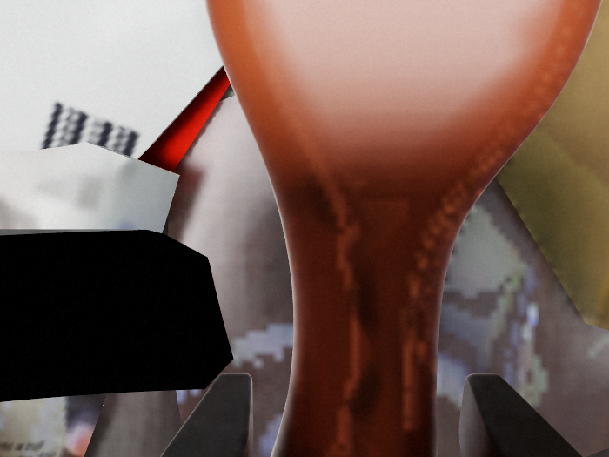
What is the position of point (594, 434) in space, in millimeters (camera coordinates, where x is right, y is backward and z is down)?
(50, -173, 35)

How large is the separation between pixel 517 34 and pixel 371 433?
4.8 centimetres

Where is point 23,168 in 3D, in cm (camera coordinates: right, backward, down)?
(-3.9, -13.9, -0.8)

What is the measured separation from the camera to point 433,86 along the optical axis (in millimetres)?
103

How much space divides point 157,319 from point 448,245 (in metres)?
0.094

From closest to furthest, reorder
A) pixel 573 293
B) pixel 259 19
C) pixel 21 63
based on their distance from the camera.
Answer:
1. pixel 259 19
2. pixel 21 63
3. pixel 573 293

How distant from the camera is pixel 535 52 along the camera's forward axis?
0.334 feet

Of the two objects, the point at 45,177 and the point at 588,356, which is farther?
the point at 588,356

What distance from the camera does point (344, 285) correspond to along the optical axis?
111mm

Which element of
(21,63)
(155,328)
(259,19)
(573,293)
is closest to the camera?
(155,328)

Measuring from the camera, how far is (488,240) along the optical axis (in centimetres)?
15.5

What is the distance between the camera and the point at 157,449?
181 millimetres

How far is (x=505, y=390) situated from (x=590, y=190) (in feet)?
0.146

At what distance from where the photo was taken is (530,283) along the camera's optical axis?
0.514ft

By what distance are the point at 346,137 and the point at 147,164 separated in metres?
0.043

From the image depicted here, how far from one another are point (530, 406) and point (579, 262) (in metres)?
0.044

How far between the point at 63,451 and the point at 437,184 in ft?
0.296

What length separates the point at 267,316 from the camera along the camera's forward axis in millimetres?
163

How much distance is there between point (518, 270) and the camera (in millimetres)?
156

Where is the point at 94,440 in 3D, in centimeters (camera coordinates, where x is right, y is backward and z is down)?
(-3.8, -18.1, 3.8)

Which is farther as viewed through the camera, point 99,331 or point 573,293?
point 573,293

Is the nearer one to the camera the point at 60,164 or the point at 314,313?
the point at 314,313

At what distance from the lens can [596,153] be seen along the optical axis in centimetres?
15.0
